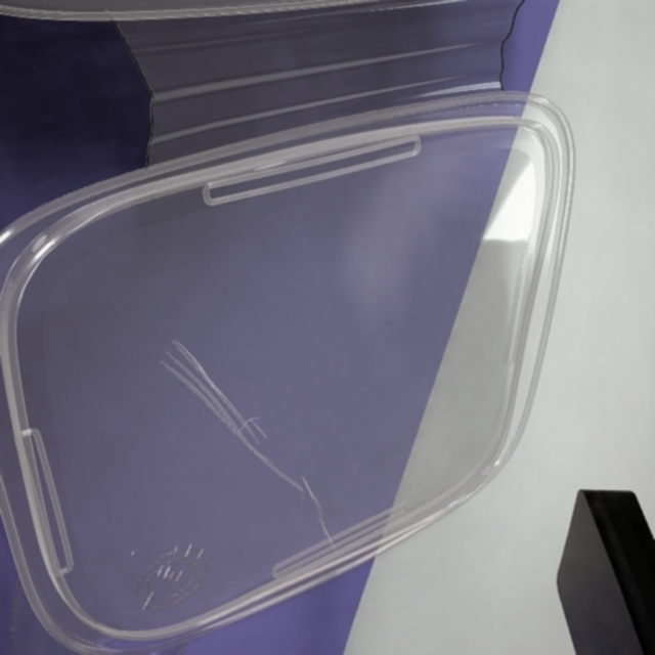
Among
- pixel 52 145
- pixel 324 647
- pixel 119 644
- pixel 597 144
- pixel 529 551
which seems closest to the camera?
pixel 52 145

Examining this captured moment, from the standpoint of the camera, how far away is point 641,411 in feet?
1.114

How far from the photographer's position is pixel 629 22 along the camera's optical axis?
0.284 m

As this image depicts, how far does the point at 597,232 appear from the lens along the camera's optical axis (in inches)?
11.74

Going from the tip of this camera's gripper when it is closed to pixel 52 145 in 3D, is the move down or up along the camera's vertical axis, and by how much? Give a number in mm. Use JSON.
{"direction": "up", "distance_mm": 63}

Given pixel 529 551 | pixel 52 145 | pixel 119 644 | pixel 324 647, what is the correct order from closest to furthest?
pixel 52 145 → pixel 119 644 → pixel 324 647 → pixel 529 551

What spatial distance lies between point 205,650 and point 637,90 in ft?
0.806

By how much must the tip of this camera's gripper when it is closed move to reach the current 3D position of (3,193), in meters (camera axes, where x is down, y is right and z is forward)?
(-0.052, -0.064, 0.049)

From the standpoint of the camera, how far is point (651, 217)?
0.315 meters

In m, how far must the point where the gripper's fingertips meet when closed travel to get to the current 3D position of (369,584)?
0.157

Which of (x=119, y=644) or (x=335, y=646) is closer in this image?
(x=119, y=644)

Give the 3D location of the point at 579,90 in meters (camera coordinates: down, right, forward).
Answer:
(-0.083, 0.088, 0.277)

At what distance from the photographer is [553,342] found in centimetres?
29.6

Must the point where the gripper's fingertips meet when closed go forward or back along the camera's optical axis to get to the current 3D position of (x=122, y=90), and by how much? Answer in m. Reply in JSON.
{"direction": "forward", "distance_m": 0.059}

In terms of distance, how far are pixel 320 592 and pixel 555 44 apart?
0.645ft

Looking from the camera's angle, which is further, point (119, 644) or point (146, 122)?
point (119, 644)

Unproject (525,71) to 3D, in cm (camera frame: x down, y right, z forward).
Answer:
(-8.4, 6.5, 25.8)

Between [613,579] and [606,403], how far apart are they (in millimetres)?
241

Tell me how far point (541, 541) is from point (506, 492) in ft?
0.118

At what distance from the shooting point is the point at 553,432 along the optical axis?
0.308m

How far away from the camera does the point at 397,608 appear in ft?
0.911

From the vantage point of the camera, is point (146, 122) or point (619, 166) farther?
point (619, 166)

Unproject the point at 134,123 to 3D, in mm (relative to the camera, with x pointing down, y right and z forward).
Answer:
(-49, -46, 189)

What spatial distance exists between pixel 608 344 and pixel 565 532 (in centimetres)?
8.0

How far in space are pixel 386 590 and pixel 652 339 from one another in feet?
0.515

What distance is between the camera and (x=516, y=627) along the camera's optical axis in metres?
0.320

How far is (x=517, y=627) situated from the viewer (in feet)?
1.051
